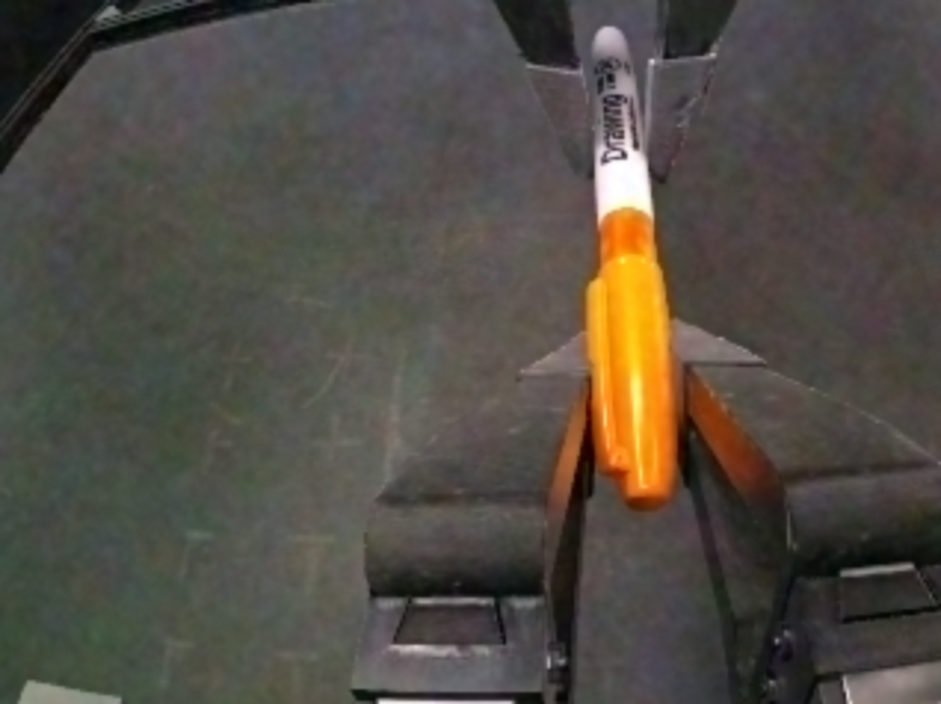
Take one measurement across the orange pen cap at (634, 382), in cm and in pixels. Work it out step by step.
True size ≈ 1.4 cm
Endpoints: (595, 384), (674, 381)
Size in the image = √((674 - 595)² + (384 - 381)²) = 79 px
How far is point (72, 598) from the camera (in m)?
0.231
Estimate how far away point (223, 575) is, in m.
0.237
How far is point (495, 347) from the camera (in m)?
0.290
